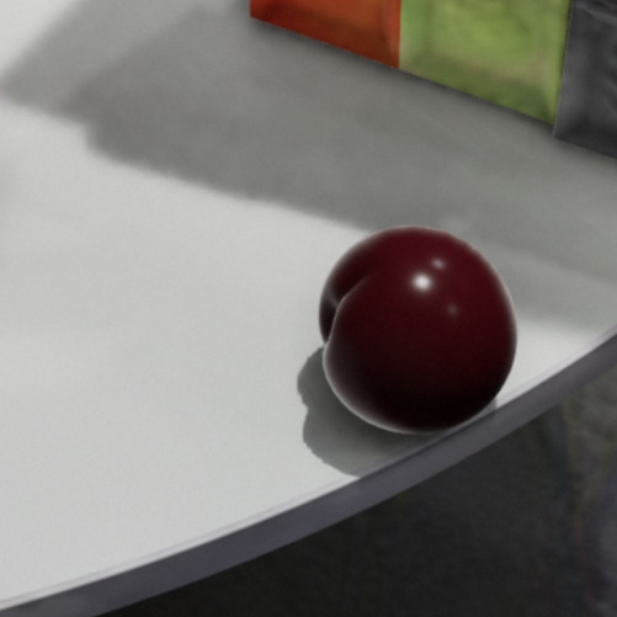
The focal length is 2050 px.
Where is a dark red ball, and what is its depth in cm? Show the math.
Pixel: (398, 335)
Endpoints: (417, 225), (417, 433)
Size in pixels = 433 - 225 = 208 px
True size ~ 5.3 cm
Depth = focal length * true size / size in pixels = 2050 * 5.3 / 208 = 52.2 cm
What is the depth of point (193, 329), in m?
0.56
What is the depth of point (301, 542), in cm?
142.4
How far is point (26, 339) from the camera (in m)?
0.55
